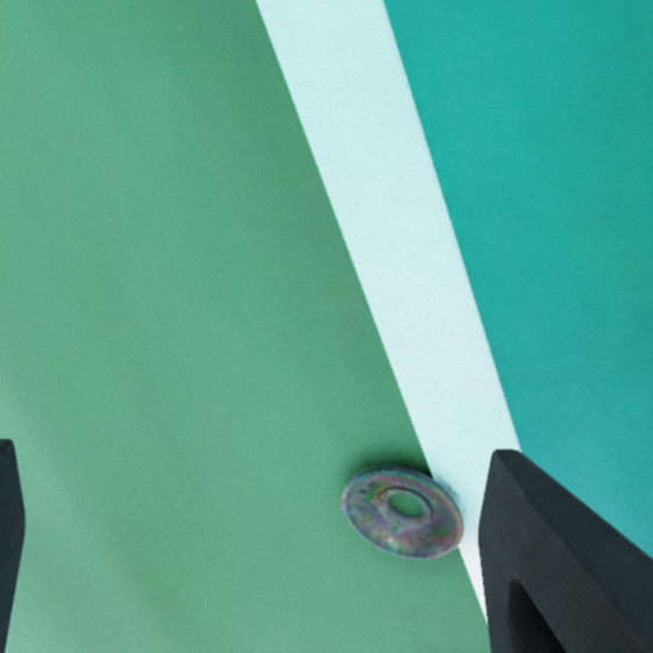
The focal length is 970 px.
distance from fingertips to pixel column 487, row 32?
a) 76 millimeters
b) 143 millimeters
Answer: b) 143 millimeters
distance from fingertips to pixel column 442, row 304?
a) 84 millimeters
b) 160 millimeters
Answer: b) 160 millimeters
